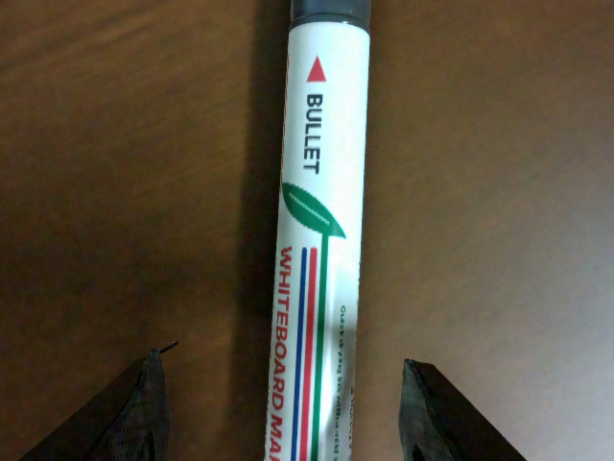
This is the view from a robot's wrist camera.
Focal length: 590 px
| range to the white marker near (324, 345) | 10.3 cm |
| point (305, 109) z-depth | 10.5 cm |
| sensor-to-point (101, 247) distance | 11.9 cm |
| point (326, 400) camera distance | 10.3 cm |
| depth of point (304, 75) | 10.5 cm |
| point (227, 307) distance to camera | 11.9 cm |
